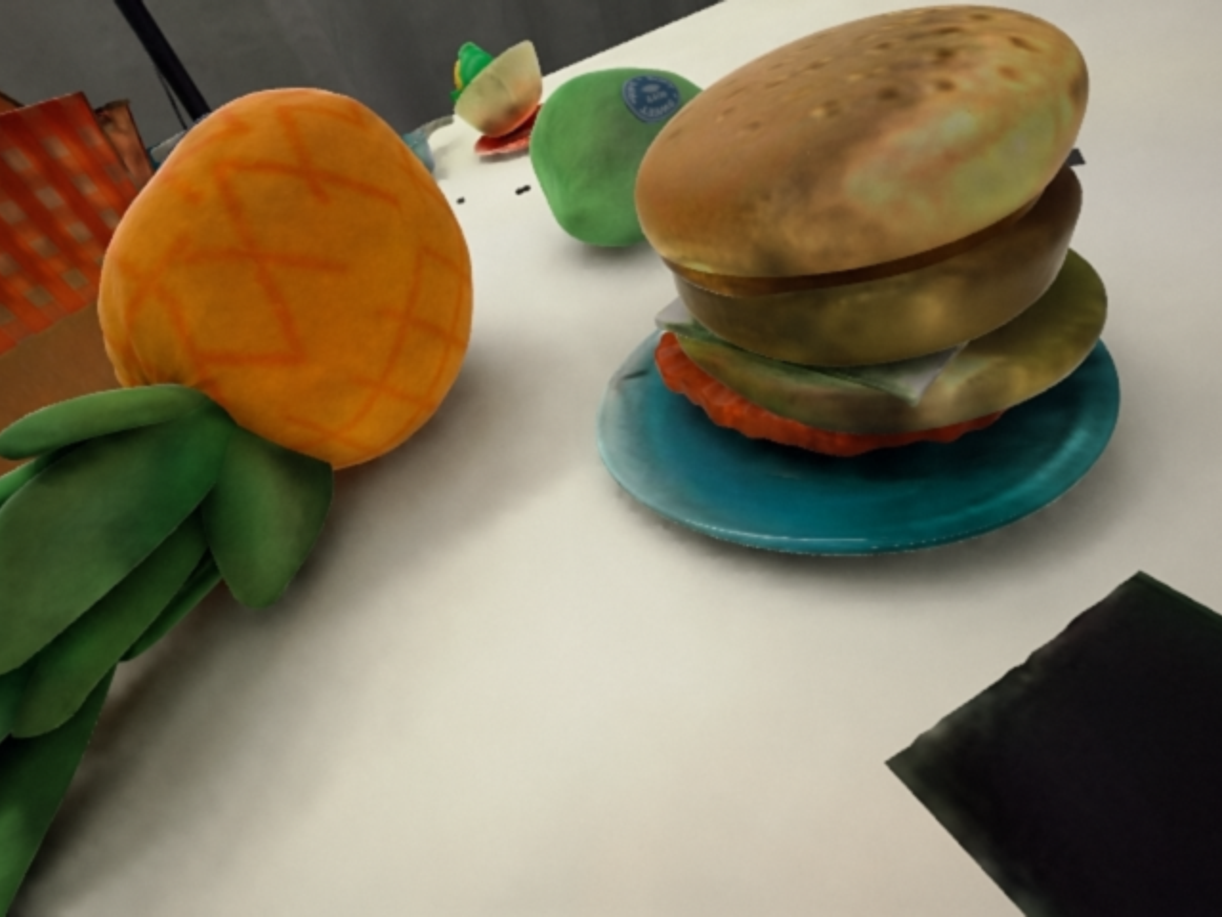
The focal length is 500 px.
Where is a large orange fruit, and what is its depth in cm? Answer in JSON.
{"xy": [285, 283], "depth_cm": 10.1}
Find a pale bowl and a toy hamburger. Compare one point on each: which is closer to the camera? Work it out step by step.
Pale bowl: pixel (508, 100), depth: about 39.2 cm
Toy hamburger: pixel (932, 312), depth: about 7.5 cm
Compare the depths: 7.5 < 39.2
Closer to the camera: toy hamburger
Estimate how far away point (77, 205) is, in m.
0.150
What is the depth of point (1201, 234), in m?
0.124
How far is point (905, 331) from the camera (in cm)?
7.8
